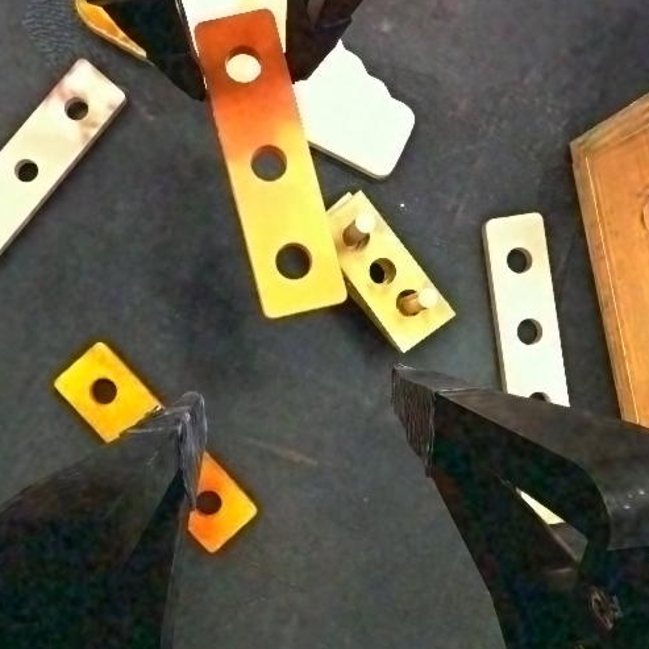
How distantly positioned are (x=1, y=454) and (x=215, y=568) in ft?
0.37

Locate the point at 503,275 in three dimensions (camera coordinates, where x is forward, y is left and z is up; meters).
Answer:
(0.269, -0.085, 0.023)

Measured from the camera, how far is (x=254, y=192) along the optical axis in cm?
18.8

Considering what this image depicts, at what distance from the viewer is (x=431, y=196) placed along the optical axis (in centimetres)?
27.2

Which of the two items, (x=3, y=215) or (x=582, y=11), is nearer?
(x=3, y=215)

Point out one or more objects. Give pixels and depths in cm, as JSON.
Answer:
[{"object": "flat wooden strip", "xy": [519, 379], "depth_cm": 26.7}, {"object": "orange flat strip", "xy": [137, 396], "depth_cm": 23.7}]

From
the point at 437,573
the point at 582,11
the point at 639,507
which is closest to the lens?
the point at 639,507

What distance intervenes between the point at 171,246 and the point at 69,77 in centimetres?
9.1

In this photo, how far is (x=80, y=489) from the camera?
3.17 inches

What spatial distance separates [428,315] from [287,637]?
16.7 cm

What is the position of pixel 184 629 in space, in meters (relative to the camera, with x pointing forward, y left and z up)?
(0.239, 0.067, -0.146)

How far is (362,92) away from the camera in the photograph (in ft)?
0.86

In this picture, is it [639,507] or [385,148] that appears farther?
[385,148]

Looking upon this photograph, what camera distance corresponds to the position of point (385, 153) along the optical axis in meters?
0.26

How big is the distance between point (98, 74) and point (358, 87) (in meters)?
0.12

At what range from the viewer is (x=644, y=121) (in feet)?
0.78

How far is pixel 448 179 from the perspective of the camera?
10.79 inches

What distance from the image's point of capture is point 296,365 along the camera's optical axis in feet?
0.84
